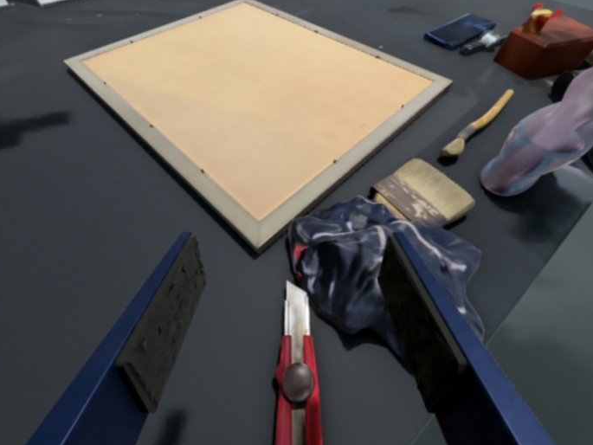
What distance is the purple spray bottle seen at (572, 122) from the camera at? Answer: The camera is 21.4 cm from the purple spray bottle seen at (572, 122).
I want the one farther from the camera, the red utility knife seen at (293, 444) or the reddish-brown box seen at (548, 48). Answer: The farther one is the reddish-brown box.
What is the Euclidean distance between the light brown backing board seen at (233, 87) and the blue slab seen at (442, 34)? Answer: About 40.5 cm apart.
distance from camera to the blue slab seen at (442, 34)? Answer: 46.5 cm from the camera.
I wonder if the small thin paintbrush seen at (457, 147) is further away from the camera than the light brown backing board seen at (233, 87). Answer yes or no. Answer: no
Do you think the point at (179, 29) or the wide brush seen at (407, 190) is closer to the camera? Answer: I'd say the wide brush seen at (407, 190).
